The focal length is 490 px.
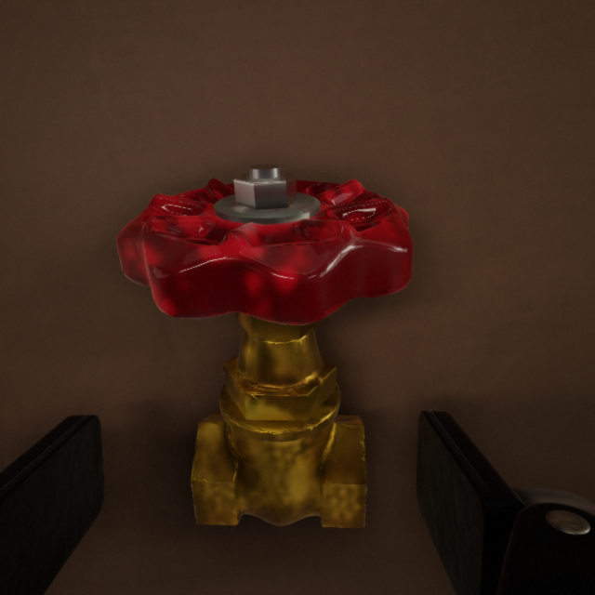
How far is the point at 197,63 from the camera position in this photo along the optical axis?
0.114 meters

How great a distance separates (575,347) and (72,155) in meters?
0.132

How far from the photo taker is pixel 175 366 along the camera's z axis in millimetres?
125

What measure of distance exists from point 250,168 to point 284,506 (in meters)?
0.068

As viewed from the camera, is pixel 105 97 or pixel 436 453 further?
pixel 105 97

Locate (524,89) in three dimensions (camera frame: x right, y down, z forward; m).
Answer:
(0.052, -0.048, 0.113)

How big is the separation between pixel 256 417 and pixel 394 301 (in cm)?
4.8

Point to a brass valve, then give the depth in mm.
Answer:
(289,279), 65 mm

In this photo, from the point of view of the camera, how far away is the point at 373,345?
0.406 feet

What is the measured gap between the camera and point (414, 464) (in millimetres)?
128

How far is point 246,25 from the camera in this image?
0.112 metres

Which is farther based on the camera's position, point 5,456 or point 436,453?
point 5,456

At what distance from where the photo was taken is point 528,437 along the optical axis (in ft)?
0.415

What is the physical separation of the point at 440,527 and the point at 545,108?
0.095m

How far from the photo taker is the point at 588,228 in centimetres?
11.8

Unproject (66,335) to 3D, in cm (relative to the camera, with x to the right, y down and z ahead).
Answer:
(-5.8, 1.0, 12.4)

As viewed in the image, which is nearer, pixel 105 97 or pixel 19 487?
pixel 19 487

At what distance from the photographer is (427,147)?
0.116m
